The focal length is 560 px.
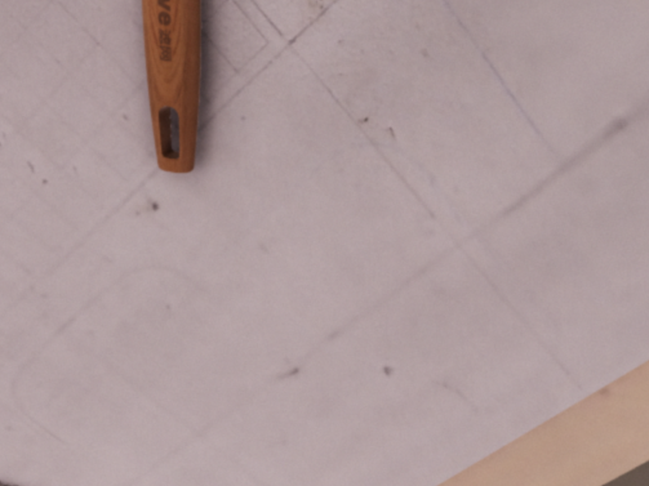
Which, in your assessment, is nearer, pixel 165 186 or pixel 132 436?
pixel 165 186

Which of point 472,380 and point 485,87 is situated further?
point 472,380

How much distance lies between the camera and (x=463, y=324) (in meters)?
0.30

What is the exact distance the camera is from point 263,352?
0.32 metres

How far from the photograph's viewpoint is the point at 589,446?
0.35 metres

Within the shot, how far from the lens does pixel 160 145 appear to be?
0.26 m

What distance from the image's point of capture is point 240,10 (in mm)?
247

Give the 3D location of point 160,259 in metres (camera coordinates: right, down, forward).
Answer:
(-0.083, 0.009, 0.299)

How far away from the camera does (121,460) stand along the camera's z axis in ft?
1.18

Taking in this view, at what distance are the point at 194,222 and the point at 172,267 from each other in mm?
29

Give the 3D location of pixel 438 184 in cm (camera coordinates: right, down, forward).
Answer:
(5.6, -2.8, 26.9)

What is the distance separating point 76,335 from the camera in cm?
32.3

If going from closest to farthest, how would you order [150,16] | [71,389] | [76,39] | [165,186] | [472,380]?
[150,16] → [76,39] → [165,186] → [472,380] → [71,389]

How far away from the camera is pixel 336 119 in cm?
26.1

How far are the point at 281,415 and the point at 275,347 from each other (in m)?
0.05

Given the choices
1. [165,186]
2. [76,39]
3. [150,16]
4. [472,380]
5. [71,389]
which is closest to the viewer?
[150,16]

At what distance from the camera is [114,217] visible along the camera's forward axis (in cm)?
29.2

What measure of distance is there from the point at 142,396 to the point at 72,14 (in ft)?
0.67

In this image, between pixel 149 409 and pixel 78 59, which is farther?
pixel 149 409

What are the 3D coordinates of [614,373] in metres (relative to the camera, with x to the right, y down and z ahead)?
(0.168, 0.076, 0.303)

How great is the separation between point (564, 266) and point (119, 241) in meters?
0.23

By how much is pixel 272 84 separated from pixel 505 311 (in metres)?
0.17

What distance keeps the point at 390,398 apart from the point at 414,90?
0.579ft
